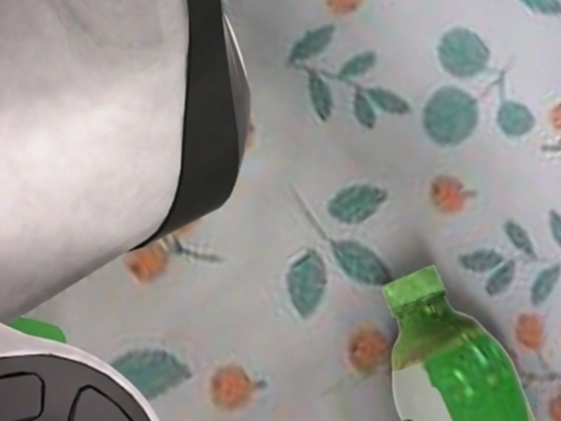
Q1. How far is the green bottle at (x=447, y=370) from me, looking through this camera?
A1. 760 millimetres

Q2. What's the camera depth reading for pixel (x=65, y=244)?
A2. 410 millimetres

Q3. Who's farther from the camera here, pixel (x=136, y=117) or pixel (x=411, y=342)?
A3. Pixel (x=411, y=342)

Q4. please estimate depth for pixel (x=463, y=389)
A4. 758 millimetres

Q5. In this picture, how far from the camera is pixel (x=37, y=60)?
A5. 397 millimetres

Q6. Quick check: how far is pixel (x=184, y=184) from pixel (x=97, y=191)?
A6. 27 millimetres

Q7. how far away is pixel (x=97, y=191) from the camera in this shot
A7. 407 millimetres

